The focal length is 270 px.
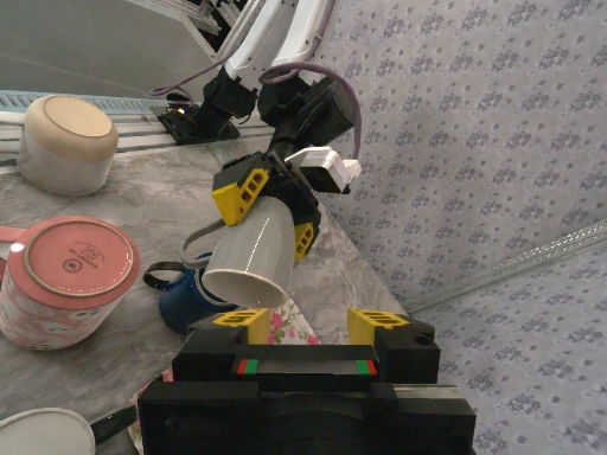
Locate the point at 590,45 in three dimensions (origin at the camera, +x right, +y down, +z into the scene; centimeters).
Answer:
(58.3, -36.9, 54.6)

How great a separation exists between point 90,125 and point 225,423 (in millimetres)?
375

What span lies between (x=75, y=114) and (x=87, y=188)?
0.095 m

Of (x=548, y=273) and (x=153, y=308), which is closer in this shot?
(x=153, y=308)

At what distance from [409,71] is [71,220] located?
2.483 ft

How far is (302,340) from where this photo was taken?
0.489 meters

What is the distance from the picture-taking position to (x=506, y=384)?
1.665ft

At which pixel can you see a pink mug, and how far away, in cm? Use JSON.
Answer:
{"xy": [94, 260], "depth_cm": 22.7}

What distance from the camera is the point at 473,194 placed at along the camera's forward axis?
28.32 inches

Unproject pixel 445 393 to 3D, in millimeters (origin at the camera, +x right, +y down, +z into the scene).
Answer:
(44, 52, 83)

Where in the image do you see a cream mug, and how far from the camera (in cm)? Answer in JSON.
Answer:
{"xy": [55, 153], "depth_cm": 29.9}

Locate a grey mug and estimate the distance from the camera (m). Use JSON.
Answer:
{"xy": [255, 244], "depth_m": 0.240}

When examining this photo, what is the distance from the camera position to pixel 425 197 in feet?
2.526

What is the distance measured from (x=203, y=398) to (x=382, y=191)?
31.47 inches

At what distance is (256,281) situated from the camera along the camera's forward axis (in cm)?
30.1

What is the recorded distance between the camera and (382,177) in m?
0.798

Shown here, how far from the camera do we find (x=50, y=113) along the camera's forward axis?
291 millimetres

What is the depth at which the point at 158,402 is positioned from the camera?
76mm

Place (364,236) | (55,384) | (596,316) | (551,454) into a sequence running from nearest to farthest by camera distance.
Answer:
(55,384) < (551,454) < (596,316) < (364,236)

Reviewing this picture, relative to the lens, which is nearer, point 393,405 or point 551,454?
point 393,405
